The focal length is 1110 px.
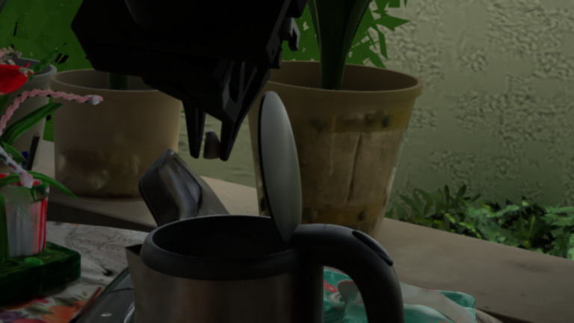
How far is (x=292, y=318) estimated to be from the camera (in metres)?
0.740

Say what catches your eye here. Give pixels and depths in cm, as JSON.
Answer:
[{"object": "dark pen", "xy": [28, 163], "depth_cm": 127.3}, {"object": "silver kettle", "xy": [200, 290], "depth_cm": 71.7}, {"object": "small silver cap", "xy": [211, 139], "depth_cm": 78.0}]

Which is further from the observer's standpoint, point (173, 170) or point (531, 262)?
point (531, 262)

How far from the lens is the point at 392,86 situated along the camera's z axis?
1684mm

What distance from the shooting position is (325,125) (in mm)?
1490

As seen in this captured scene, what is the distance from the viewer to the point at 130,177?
176.4 cm

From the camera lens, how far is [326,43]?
5.133 ft

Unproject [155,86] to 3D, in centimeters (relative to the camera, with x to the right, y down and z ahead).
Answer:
(-6.5, -3.7, 55.3)

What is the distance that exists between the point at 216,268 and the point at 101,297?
0.309 m

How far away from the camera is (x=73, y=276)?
1311 millimetres

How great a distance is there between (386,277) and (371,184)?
2.664 ft

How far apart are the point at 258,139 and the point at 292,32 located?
0.376 feet

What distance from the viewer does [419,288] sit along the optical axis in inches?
44.12

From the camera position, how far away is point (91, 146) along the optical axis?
174.7 centimetres

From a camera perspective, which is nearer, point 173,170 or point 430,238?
point 173,170

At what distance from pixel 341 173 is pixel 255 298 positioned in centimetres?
80.7

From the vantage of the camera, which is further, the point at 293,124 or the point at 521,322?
the point at 293,124

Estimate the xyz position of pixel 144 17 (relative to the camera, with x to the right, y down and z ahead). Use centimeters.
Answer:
(-6.6, -6.7, 51.5)
